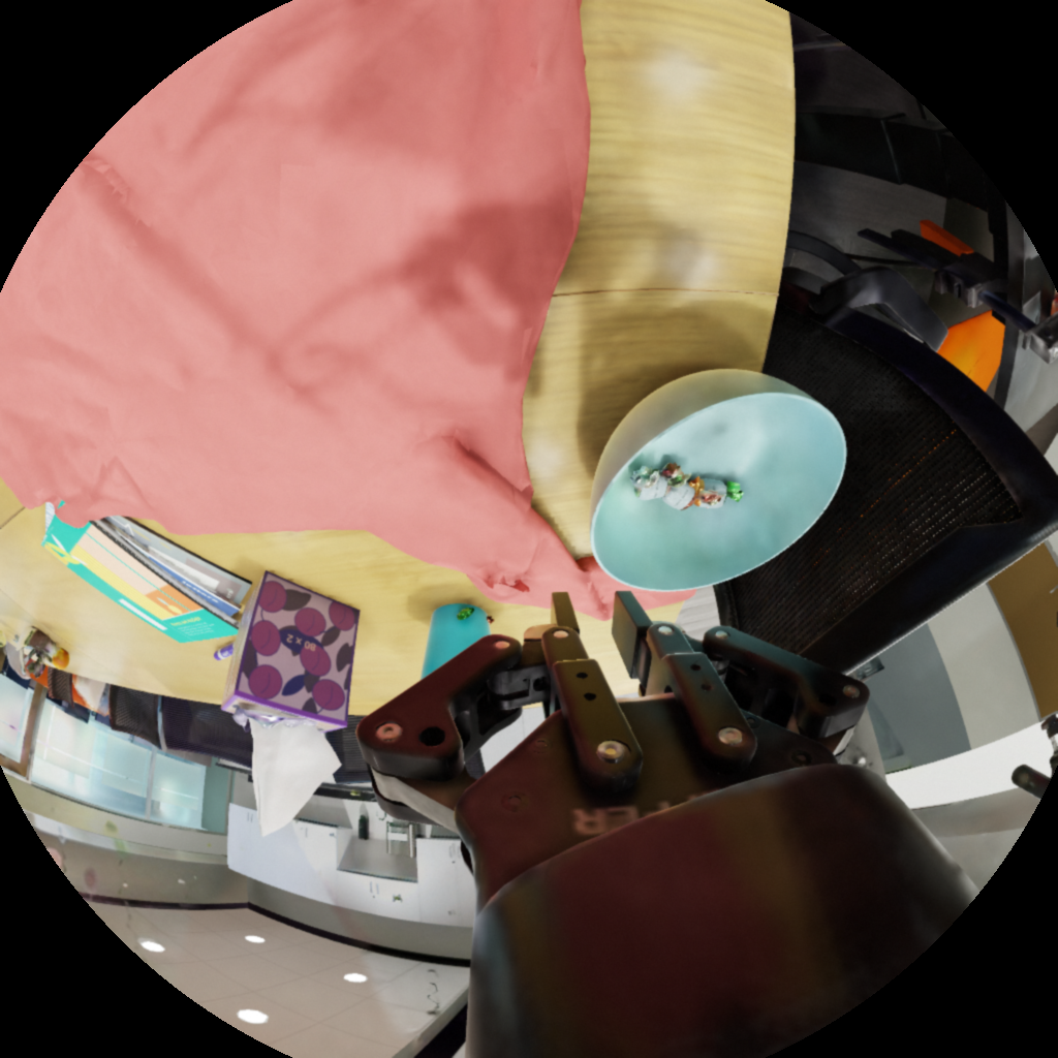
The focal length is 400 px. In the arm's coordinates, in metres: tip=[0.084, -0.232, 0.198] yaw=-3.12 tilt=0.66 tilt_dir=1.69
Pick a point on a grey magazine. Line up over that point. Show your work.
Grey magazine: pixel (230, 589)
Where the gripper would land: (554, 434)
Gap right in the image ≈ -0.339 m
Gap up in the image ≈ -0.163 m
Image right, in the arm's axes = (cos(yaw), sin(yaw)) = (cos(-3.12), sin(-3.12)) = (-1.000, -0.022)
Image up, in the arm's axes = (-sin(yaw), cos(yaw)) = (0.022, -1.000)
Move = gap right · image right + gap up · image up = -0.339 · (-1.000, -0.022) + (-0.163) · (0.022, -1.000) = (0.335, 0.170) m
Target = tip + move = (0.084, -0.232) + (0.335, 0.170) = (0.419, -0.062) m
Distance to move = √(0.335² + 0.170²) = 0.376 m
Lined up before the move (within 0.02 m)? 0.376 ≥ 0.02, so no
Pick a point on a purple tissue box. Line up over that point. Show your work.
Purple tissue box: pixel (276, 659)
Where the gripper would land: (554, 434)
Gap right in the image ≈ -0.248 m
Gap up in the image ≈ -0.156 m
Image right, in the arm's axes = (cos(yaw), sin(yaw)) = (cos(-3.12), sin(-3.12)) = (-1.000, -0.022)
Image up, in the arm's axes = (-sin(yaw), cos(yaw)) = (0.022, -1.000)
Move = gap right · image right + gap up · image up = -0.248 · (-1.000, -0.022) + (-0.156) · (0.022, -1.000) = (0.245, 0.161) m
Target = tip + move = (0.084, -0.232) + (0.245, 0.161) = (0.329, -0.071) m
Distance to move = √(0.245² + 0.161²) = 0.293 m
Lined up before the move (within 0.02 m)? 0.293 ≥ 0.02, so no
